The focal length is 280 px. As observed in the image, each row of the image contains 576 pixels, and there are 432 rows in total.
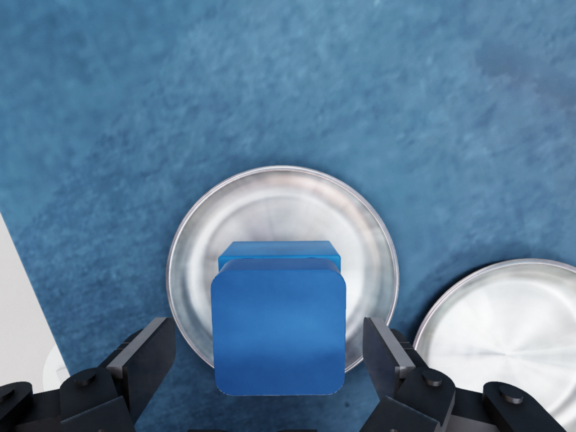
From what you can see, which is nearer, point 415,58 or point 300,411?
point 415,58

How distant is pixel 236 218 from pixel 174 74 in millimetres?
93

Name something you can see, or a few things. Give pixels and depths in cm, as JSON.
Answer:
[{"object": "blue building block", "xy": [276, 299], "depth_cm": 12.4}]

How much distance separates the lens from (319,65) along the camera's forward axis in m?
0.168

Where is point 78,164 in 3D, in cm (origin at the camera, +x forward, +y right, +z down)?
(17.5, -13.0, -3.2)

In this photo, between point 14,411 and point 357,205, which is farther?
point 357,205

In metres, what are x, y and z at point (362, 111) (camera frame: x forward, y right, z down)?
(0.171, 0.045, -0.063)

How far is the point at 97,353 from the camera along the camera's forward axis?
190mm

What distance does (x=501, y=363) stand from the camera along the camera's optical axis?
0.619 ft

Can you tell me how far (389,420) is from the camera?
6.2 cm

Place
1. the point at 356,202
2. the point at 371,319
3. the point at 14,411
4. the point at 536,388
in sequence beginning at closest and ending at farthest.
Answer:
1. the point at 14,411
2. the point at 371,319
3. the point at 356,202
4. the point at 536,388

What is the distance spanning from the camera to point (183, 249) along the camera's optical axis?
0.173m

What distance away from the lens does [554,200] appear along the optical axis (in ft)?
0.584

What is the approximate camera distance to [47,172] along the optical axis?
0.575 feet

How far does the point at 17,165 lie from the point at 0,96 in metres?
0.041

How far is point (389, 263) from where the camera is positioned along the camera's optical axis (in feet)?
0.558

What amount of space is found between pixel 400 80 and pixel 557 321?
18.7cm

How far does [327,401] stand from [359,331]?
5.8cm
